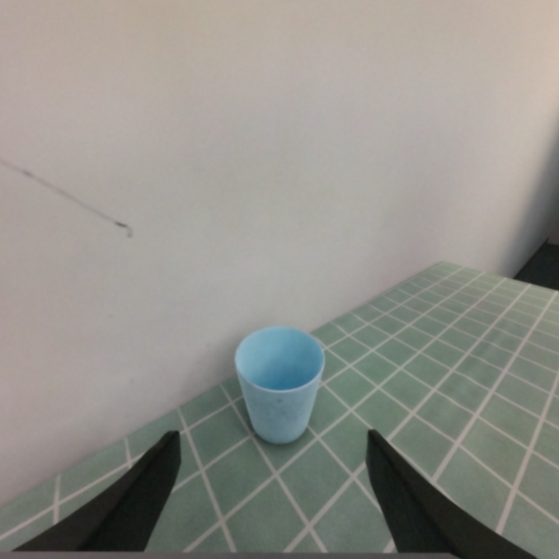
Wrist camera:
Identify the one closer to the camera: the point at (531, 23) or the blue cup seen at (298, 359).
The blue cup seen at (298, 359)
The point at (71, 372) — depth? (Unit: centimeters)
17 centimeters
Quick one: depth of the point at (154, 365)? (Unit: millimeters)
214 millimeters
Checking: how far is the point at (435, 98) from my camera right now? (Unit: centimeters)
36 centimeters
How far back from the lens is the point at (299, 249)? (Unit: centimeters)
28 centimeters
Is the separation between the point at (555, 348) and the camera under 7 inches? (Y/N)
N
